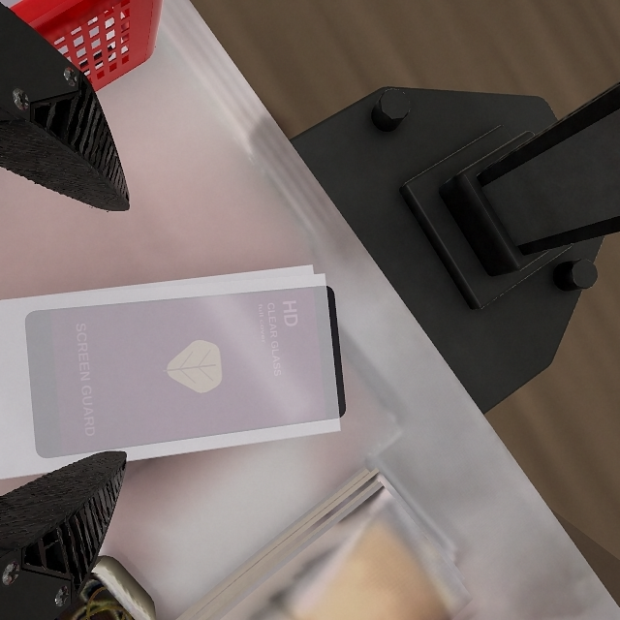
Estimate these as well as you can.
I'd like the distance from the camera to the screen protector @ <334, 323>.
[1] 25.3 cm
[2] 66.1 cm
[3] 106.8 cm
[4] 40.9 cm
1
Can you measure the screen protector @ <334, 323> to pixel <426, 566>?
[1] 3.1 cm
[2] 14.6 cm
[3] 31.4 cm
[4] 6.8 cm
2
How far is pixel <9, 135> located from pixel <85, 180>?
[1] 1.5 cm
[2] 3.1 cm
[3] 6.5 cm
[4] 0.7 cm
2
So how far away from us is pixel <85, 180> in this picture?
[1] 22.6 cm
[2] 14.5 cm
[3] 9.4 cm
2
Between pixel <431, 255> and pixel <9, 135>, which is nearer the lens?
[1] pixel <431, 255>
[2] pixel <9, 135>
2
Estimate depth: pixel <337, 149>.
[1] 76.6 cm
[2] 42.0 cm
1
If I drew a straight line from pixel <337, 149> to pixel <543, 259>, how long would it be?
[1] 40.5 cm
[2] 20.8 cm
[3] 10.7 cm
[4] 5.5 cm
1
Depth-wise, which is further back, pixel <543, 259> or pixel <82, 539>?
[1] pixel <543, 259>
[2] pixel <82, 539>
1
